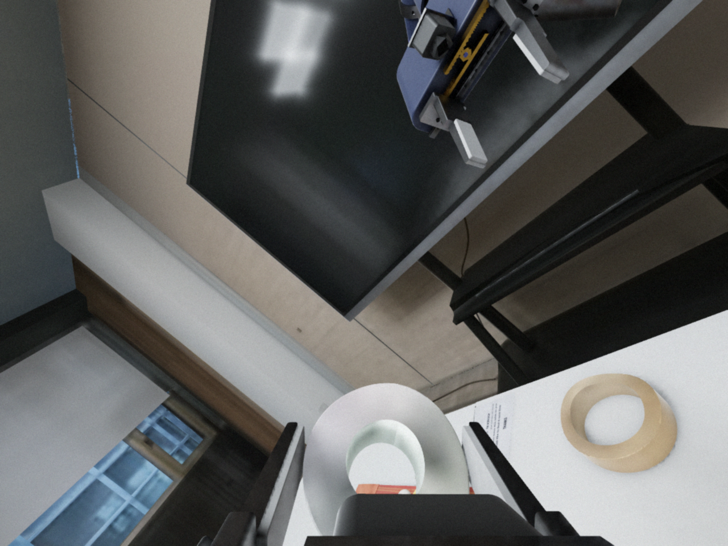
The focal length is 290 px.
Give me the difference in range between the surface at (542, 398) and the white tape roll located at (335, 431), the first being farther. Measure in cm.
29.6 centimeters farther.
Give me the difference in range between the surface at (495, 419) and the surface at (453, 476), the first being farther. Measure in cm.
34.8 centimeters farther.
Give me the difference in range between the surface at (638, 372) and the tan tape roll located at (664, 425), the first being farther. Measure in cm.
6.9 centimeters farther.
Give me the difference in range between the surface at (513, 460) and the surface at (691, 519), the first being farther. Measure in cm.
16.0 centimeters farther.
What's the depth of the surface at (670, 482) in this frame (cm)?
It's about 25.6 centimeters away.
How far is the surface at (495, 419) located from the surface at (453, 476) (cm)?
That's roughly 41.7 centimeters.
Length of the straight line joining the surface at (542, 398) and the white tape roll located at (335, 431) (cm)?
That's roughly 41.5 centimeters.
Find the real distance, not the image one, between the tan tape roll located at (664, 425) and the surface at (670, 482). Measure in cm.
About 4.5 centimeters.
